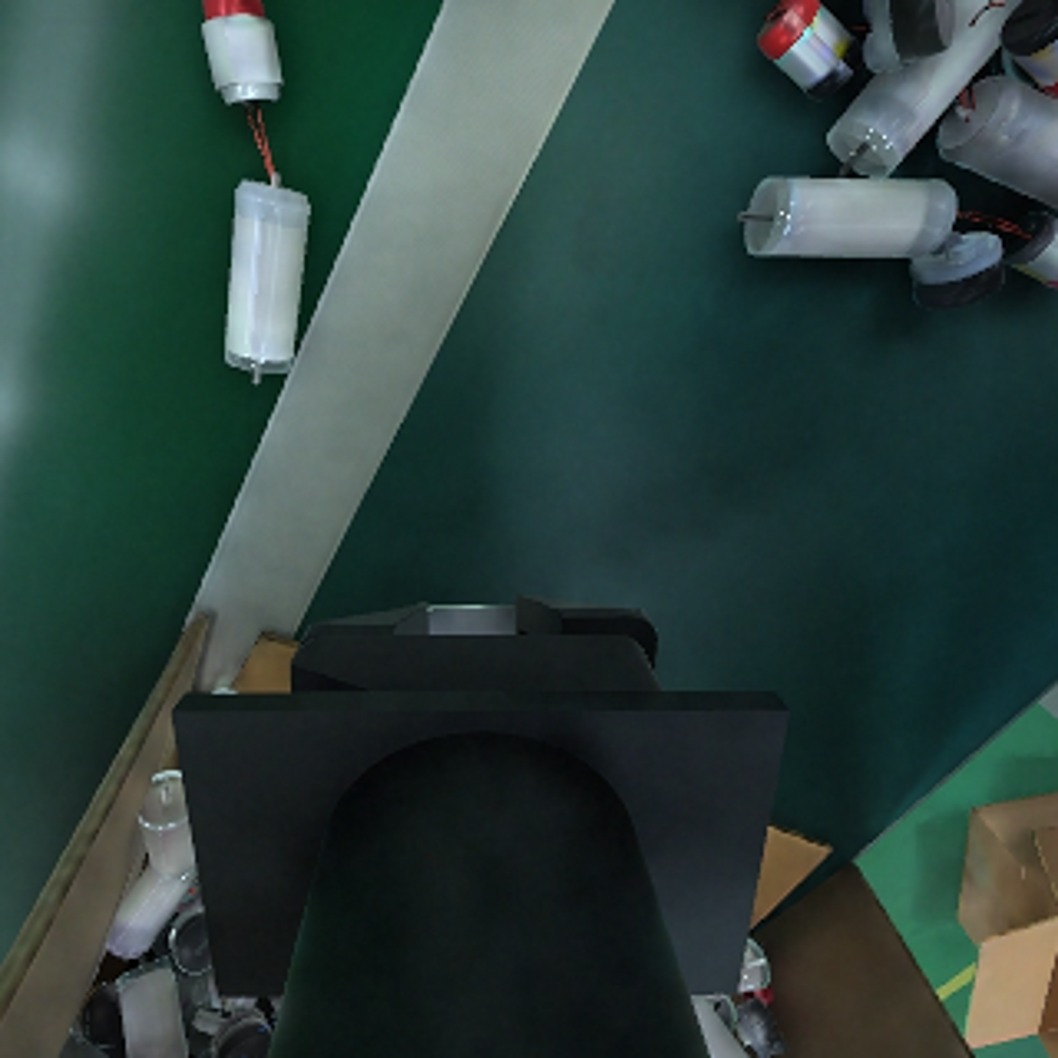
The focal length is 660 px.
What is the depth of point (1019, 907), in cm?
129.2
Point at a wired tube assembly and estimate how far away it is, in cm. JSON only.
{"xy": [252, 315], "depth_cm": 19.4}
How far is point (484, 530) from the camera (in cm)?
24.7
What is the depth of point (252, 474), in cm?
23.5
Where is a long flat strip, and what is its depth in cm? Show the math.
Location: (481, 157)
Endpoints: (318, 302), (432, 360)
Span in the image = sqrt((432 - 318)^2 + (360 - 302)^2) = 128 px
Actual span: about 4.0 cm
Depth = focal length * actual span / span in the image = 660 * 4.0 / 128 = 20.6 cm
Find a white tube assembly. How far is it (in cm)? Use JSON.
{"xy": [904, 87], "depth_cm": 17.1}
